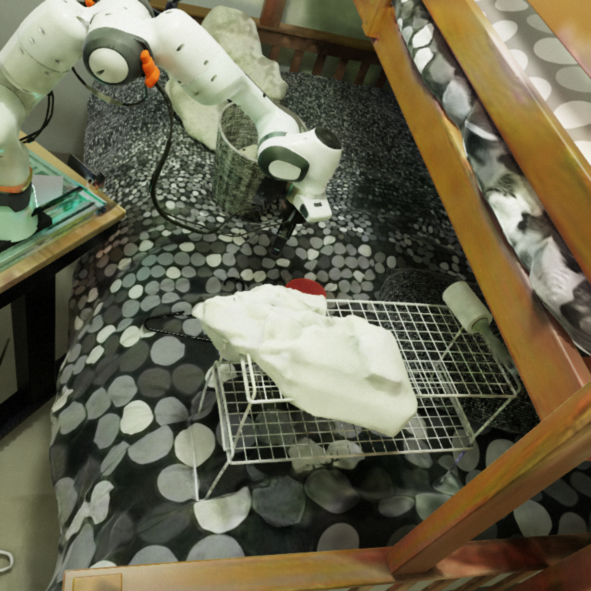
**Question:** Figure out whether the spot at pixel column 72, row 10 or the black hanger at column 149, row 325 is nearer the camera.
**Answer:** The spot at pixel column 72, row 10.

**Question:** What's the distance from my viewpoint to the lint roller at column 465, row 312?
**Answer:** 1.28 m.

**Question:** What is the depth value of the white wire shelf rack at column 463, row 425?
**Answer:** 1.36 m.

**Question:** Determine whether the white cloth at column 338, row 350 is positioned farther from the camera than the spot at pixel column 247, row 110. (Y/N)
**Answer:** N.

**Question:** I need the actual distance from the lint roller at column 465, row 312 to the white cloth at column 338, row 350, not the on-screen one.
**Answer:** 0.36 m.

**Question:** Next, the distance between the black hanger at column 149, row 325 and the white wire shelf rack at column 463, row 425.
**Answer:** 0.78 m.

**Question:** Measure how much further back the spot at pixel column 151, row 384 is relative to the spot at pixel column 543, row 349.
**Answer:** 0.60 m.

